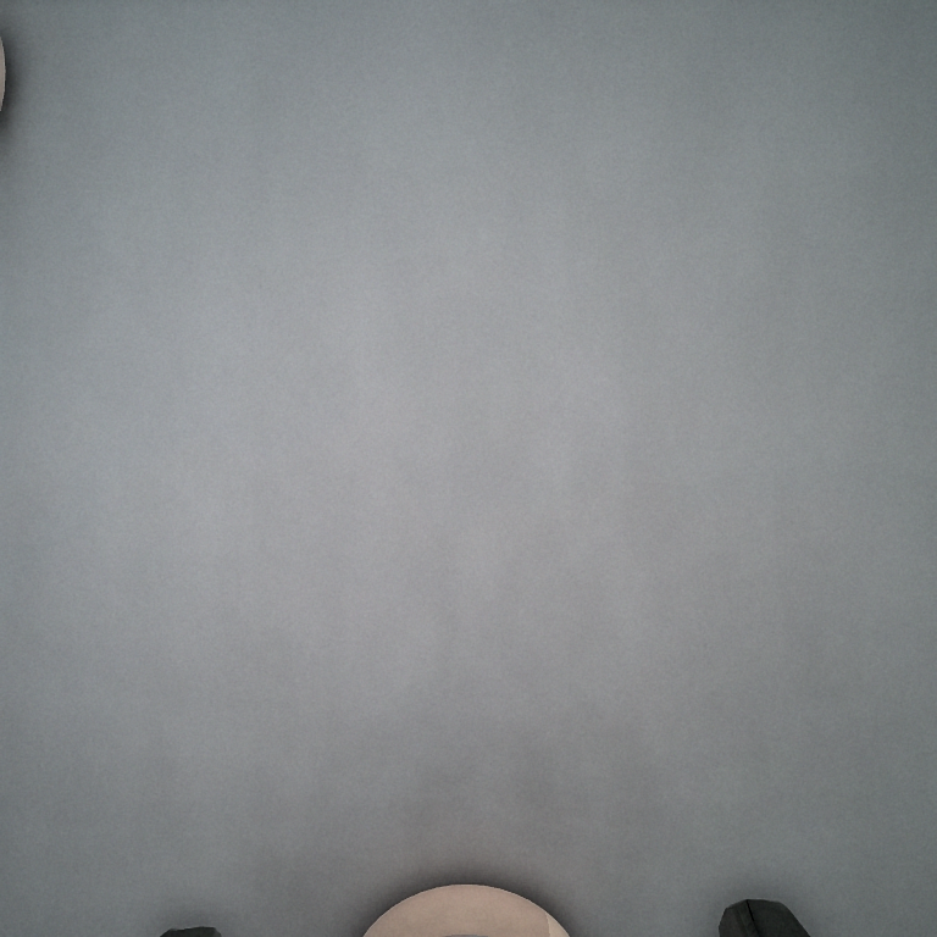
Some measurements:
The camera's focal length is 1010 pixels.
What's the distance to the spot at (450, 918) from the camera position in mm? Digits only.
99

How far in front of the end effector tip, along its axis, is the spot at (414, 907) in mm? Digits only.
8

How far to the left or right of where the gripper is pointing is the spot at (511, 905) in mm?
right: 4

